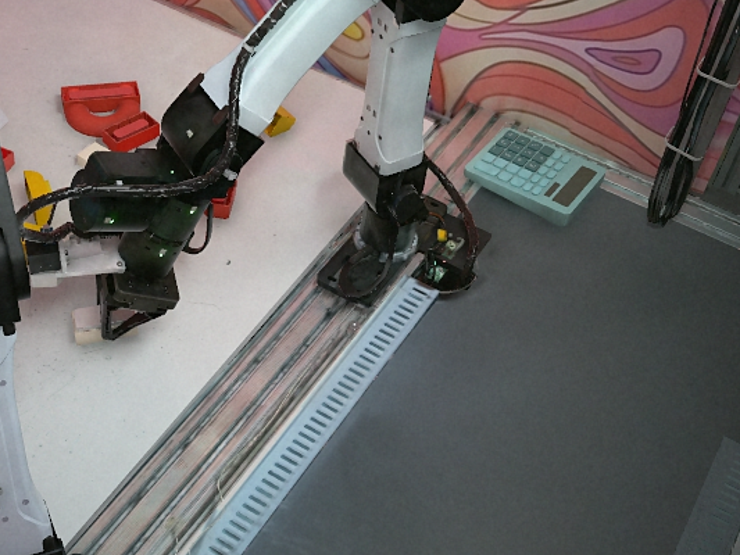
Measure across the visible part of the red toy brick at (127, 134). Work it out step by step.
Actual size ≈ 6.9 cm
Opposite edges: (105, 144), (156, 122)
Size in pixels = √((156 - 105)² + (144 - 122)²) = 56 px
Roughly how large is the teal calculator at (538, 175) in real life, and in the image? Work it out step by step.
Actual size ≈ 15.0 cm
Opposite edges: (483, 147), (588, 200)
Size in pixels = √((588 - 483)² + (200 - 147)²) = 118 px
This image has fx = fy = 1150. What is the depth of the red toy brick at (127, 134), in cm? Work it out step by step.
Distance = focal length · actual size / size in pixels = 1150 · 6.9 / 56 = 141.7 cm
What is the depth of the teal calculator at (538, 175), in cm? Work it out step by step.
Distance = focal length · actual size / size in pixels = 1150 · 15.0 / 118 = 146.2 cm
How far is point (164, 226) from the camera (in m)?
1.077
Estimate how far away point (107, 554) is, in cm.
102.1
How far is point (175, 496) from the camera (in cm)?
107.9
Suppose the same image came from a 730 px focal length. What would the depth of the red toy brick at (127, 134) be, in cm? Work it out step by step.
Distance = focal length · actual size / size in pixels = 730 · 6.9 / 56 = 89.9 cm
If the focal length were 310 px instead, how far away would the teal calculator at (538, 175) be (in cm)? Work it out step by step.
Distance = focal length · actual size / size in pixels = 310 · 15.0 / 118 = 39.4 cm
